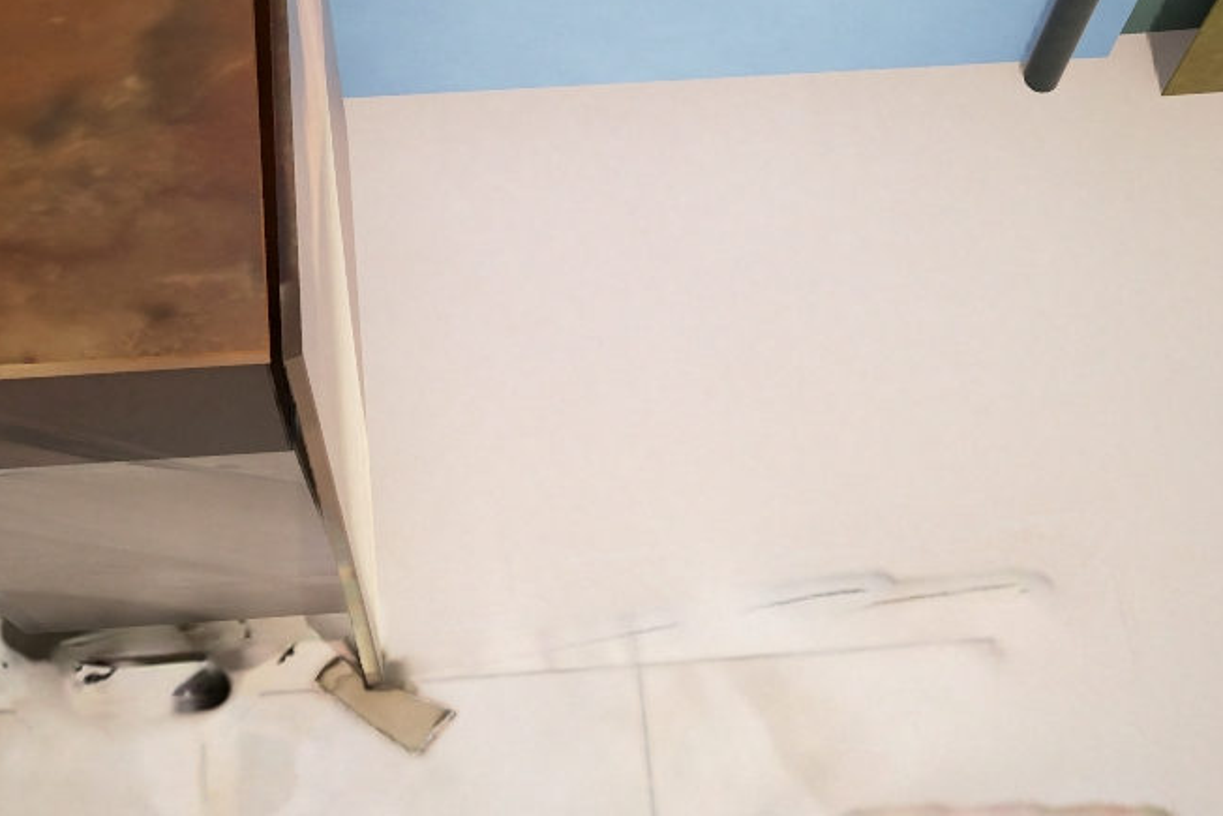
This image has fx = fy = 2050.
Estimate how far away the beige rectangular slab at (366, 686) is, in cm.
184.2
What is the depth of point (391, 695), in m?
1.81
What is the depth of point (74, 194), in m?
1.18
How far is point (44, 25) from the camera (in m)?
1.23
